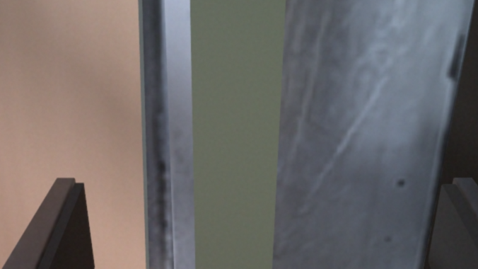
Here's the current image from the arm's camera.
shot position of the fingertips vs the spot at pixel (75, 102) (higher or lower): Lower.
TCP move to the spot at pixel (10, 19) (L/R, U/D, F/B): Left 0.099 m, up 0.009 m and forward 0.126 m.
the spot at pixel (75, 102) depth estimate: 0.269 m.
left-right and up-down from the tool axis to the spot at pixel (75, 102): Left 0.077 m and down 0.028 m.
